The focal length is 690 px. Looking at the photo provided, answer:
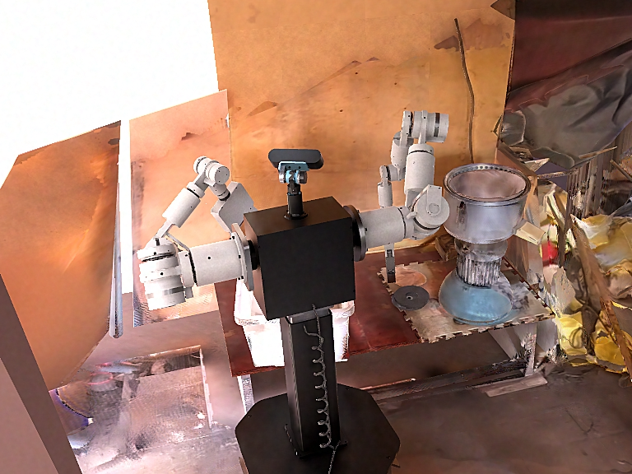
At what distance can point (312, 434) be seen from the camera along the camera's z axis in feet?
7.51

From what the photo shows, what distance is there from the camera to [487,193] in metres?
2.74

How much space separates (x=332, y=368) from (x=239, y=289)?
58.5cm

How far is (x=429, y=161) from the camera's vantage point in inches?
88.62

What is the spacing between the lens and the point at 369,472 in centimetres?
222.4

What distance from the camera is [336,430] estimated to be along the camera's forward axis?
2317 mm

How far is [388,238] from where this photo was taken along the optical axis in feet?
6.84

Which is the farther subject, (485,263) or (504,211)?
(485,263)

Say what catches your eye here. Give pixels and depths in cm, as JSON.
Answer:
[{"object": "crumpled yellow packaging", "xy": [605, 355], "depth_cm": 302.8}, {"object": "large round bowl", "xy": [473, 188], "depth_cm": 274.3}, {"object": "dark grey grindstone", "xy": [420, 300], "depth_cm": 289.8}, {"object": "wooden stick", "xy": [615, 327], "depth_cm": 303.3}]

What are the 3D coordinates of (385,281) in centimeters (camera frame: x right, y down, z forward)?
(31.0, 19.7, 307.8)

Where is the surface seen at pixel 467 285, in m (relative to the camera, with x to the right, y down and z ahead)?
(0.608, 0.197, 2.775)

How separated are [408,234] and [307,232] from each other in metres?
0.35

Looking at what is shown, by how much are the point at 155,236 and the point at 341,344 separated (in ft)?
2.67

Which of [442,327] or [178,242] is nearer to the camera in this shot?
[178,242]

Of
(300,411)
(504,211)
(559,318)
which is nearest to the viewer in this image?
(300,411)

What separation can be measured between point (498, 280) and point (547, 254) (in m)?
0.60

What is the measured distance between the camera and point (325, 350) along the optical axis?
85.15 inches

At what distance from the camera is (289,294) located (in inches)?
79.40
